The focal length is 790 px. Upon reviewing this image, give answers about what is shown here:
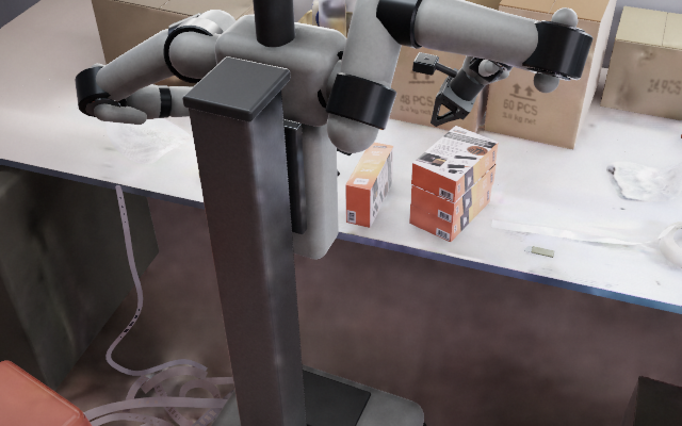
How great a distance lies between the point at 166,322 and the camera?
95.81 inches

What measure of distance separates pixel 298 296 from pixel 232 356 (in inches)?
41.40

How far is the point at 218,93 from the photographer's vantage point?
1.107 m

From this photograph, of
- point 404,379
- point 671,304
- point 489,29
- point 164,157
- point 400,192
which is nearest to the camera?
point 489,29

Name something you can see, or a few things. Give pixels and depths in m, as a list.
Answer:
- crumpled plastic wrap (626, 184): 1.752 m

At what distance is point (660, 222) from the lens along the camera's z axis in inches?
65.68

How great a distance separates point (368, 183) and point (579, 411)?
3.294 feet

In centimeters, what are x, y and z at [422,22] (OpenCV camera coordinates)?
(11.5, -26.9, 111.7)

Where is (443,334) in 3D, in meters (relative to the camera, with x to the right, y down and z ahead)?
(0.309, 0.367, 2.376)

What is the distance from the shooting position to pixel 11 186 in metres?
1.880

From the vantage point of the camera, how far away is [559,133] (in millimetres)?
1858

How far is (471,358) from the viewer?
2.305 metres

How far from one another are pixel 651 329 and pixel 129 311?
5.248 ft

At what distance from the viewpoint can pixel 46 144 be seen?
6.321 feet

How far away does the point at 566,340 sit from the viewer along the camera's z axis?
7.716ft

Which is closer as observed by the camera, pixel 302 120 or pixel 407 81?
pixel 302 120

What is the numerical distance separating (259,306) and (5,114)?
1.089 meters

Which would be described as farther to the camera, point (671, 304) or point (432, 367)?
point (432, 367)
